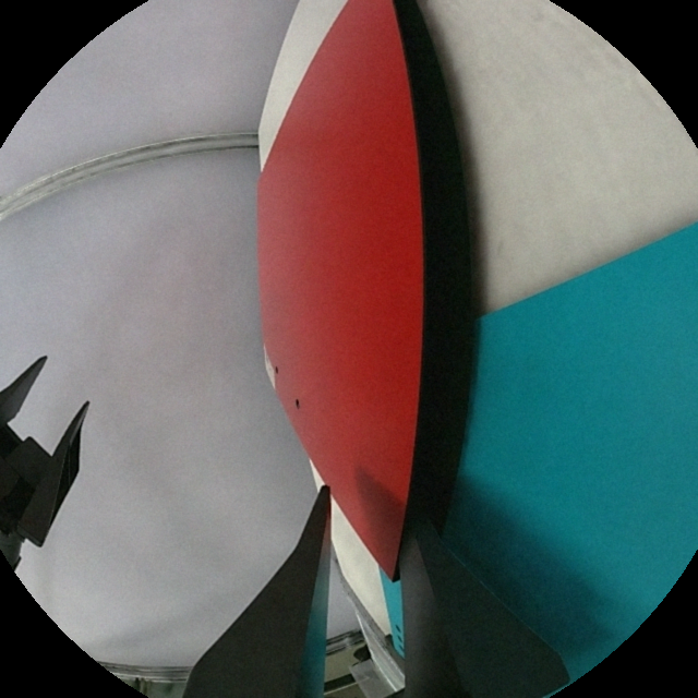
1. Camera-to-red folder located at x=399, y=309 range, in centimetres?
6.2
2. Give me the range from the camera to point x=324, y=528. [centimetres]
6.6
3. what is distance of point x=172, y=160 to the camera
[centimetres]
31.1
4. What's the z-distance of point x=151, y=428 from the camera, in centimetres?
30.9
